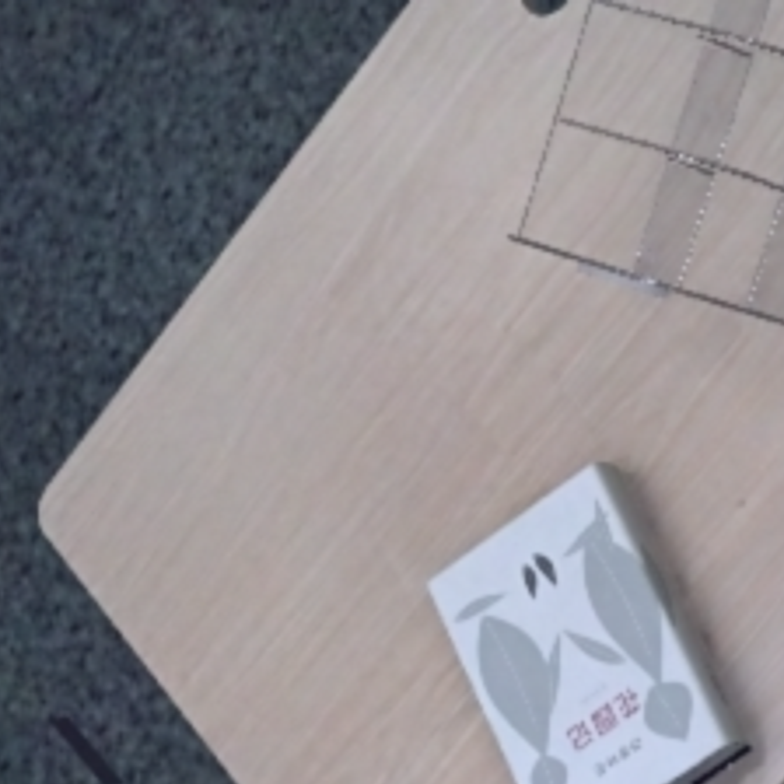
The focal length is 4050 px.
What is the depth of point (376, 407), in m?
2.74
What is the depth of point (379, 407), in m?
2.74
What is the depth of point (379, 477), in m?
2.73
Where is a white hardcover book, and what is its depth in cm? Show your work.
Location: (607, 747)
Endpoints: (486, 714), (691, 616)
Span in pixels = sqrt((691 - 486)^2 + (714 - 616)^2) = 227 px
True span: about 15.4 cm
Distance = focal length * true span / span in pixels = 4050 * 15.4 / 227 = 274.8 cm
